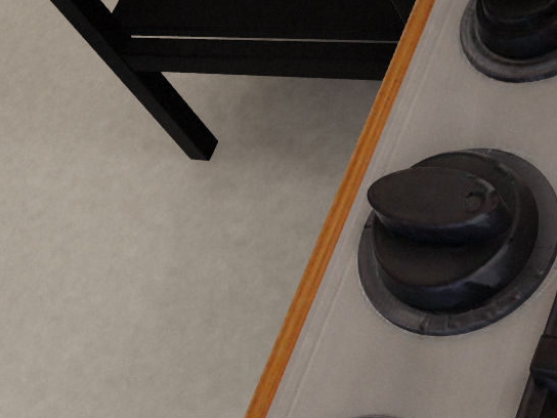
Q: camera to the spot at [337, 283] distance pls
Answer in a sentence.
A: It's roughly 13.2in from the lens.
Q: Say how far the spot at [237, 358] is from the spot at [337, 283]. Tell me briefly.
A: approx 28.2in
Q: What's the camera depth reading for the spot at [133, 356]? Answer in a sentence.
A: I'd estimate 43.1in.
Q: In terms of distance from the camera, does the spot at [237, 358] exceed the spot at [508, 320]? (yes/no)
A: Yes
